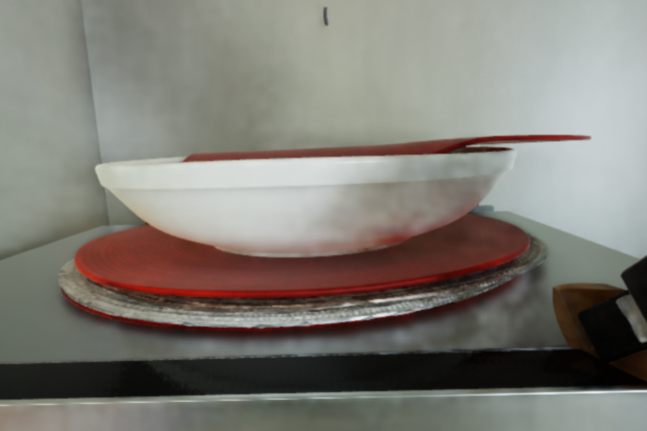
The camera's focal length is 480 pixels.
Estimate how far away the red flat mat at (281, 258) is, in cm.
32.9
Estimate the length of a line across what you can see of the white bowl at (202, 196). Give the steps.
Actual size ≈ 23.4 cm
Edge pixels: (132, 211), (484, 198)
Size in pixels = √((484 - 132)² + (211 - 198)²) = 352 px
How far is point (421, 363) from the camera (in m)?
0.20
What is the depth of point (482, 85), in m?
0.63
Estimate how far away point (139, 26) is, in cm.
66.2
